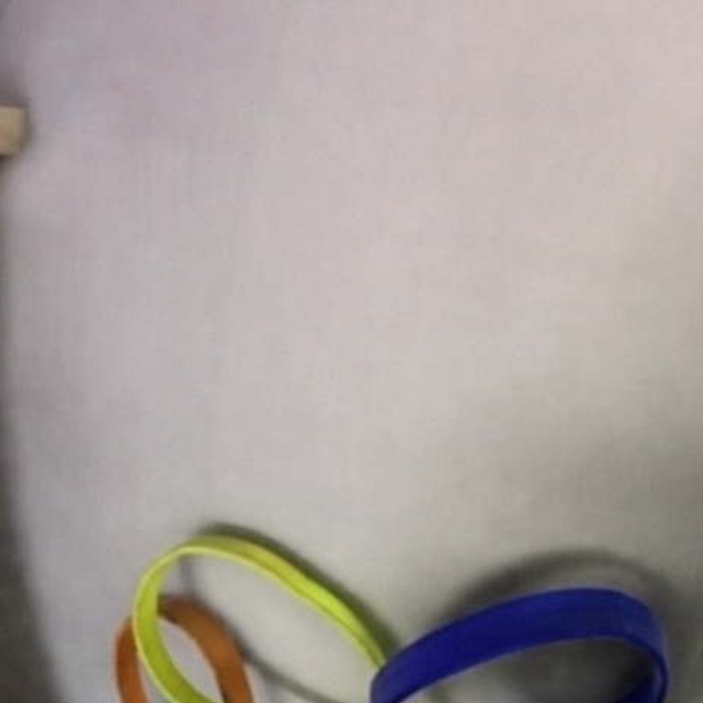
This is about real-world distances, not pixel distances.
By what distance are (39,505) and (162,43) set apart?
15.9 centimetres

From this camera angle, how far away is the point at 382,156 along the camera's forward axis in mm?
120

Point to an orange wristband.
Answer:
(128,654)

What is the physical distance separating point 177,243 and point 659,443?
0.399 feet

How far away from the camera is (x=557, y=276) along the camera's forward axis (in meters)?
0.110

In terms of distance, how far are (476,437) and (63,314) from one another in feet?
0.416

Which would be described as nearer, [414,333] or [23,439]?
[414,333]

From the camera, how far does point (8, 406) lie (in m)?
0.189

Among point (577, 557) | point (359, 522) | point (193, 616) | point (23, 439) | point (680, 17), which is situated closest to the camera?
point (680, 17)

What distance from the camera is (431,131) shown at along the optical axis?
0.115 metres

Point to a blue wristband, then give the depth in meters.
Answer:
(646, 629), 0.098 meters

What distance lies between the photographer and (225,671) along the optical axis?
15.1cm

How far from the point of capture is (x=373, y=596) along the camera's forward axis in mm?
141

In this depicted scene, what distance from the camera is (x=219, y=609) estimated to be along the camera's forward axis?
0.164 m

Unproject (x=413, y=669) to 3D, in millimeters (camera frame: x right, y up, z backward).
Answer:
(11, -63, -104)

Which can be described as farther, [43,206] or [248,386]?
[43,206]

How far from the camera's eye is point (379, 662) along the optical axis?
13.4 cm

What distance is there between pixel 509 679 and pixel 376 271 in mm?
106

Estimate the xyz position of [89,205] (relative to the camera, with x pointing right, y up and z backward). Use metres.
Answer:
(-0.075, 0.042, -0.155)
